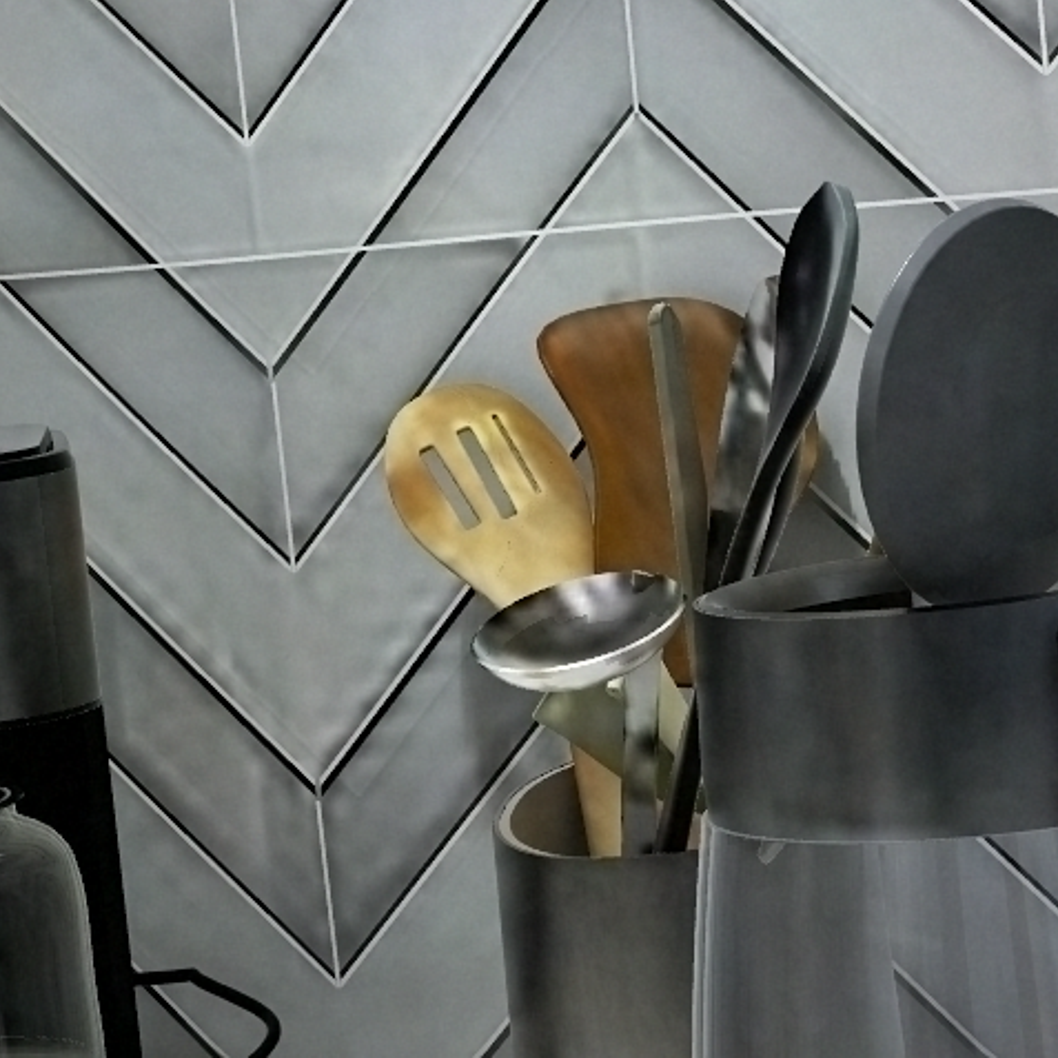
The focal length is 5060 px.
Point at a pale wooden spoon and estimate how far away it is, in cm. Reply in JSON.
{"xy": [495, 560], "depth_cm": 163.2}
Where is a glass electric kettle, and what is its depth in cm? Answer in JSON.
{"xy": [1001, 821], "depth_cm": 113.2}
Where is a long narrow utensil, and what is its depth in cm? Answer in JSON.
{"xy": [682, 491], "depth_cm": 135.6}
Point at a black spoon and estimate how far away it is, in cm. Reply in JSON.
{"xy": [817, 318], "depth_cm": 127.8}
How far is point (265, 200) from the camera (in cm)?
174.9
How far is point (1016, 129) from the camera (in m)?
1.62
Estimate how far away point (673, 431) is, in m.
1.35
